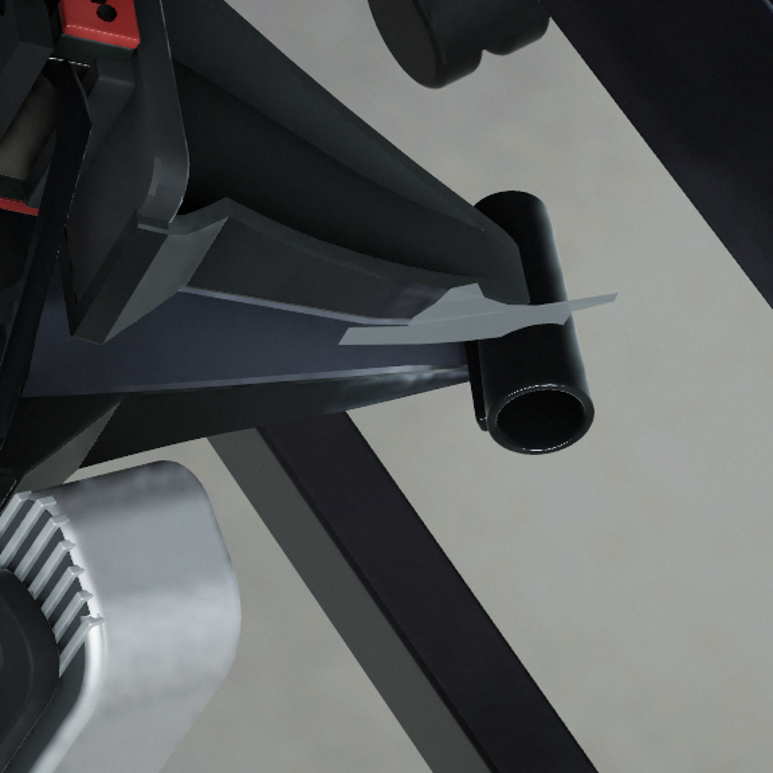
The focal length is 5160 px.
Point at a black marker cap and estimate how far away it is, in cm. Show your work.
Position in the image: (538, 409)
Edges: (515, 330), (544, 454)
Size in the image = √((544 - 515)² + (454 - 330)²) = 127 px
Real size ≈ 1.7 cm
Depth = focal length × real size / size in the image = 5160 × 1.7 / 127 = 69.1 cm
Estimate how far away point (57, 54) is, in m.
0.623
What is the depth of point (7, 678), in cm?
57.3
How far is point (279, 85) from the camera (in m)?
0.675
